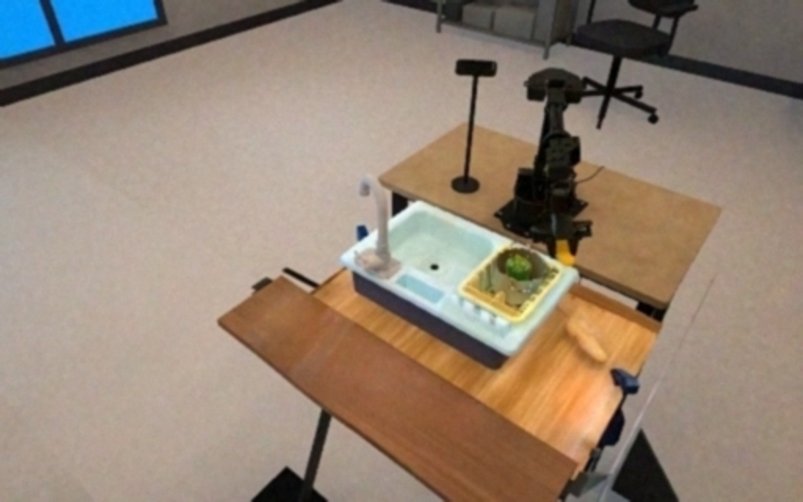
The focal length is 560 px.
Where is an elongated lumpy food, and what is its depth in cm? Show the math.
Position in the image: (593, 347)
Edge pixels: (567, 323), (606, 362)
Size in pixels = sqrt((606 - 567)^2 + (362 - 323)^2) = 55 px
Real size ≈ 9.7 cm
Distance = focal length * real size / size in pixels = 560 * 9.7 / 55 = 98.8 cm
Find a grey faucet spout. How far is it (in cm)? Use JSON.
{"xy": [370, 261], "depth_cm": 101.1}
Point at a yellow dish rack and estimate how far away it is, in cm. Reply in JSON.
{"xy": [507, 311], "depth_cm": 97.6}
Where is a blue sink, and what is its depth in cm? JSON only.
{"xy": [422, 243], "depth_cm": 120.9}
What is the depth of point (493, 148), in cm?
164.5
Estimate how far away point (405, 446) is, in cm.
76.9
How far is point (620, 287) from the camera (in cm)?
119.3
